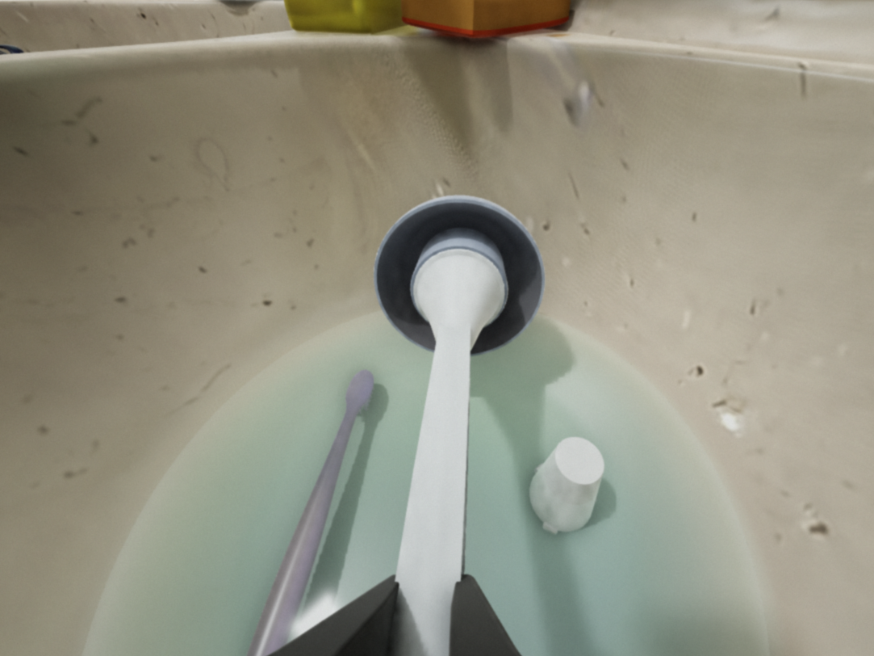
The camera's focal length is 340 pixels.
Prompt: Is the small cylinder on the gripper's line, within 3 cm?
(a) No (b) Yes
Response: a

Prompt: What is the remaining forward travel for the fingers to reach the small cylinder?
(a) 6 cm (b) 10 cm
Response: b

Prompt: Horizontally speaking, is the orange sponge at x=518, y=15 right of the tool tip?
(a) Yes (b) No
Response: a

